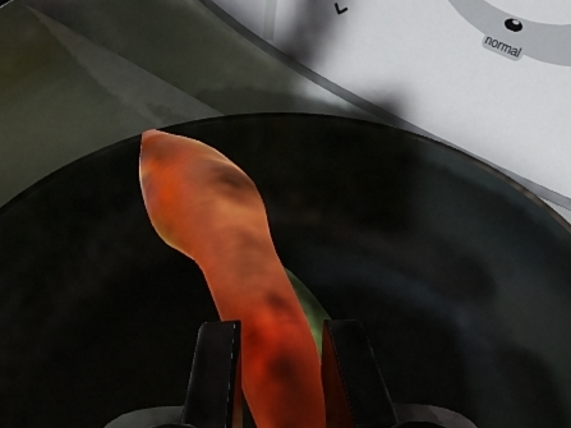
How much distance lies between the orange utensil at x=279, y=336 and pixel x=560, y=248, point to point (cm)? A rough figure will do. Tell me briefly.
About 12 cm apart.
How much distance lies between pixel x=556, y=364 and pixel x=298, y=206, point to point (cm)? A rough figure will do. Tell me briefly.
About 10 cm apart.
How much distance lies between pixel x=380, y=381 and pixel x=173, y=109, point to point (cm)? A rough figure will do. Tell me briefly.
About 22 cm apart.
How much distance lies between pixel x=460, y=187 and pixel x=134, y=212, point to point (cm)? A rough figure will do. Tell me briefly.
About 11 cm apart.
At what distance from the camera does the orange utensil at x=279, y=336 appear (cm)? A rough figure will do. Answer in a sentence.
It's about 14 cm away.
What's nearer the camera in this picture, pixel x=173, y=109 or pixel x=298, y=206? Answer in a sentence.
Pixel x=298, y=206 is the nearer one.
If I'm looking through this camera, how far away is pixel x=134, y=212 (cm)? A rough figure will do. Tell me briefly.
Somewhere near 26 cm.
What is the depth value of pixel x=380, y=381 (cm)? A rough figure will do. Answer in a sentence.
I'd estimate 11 cm.
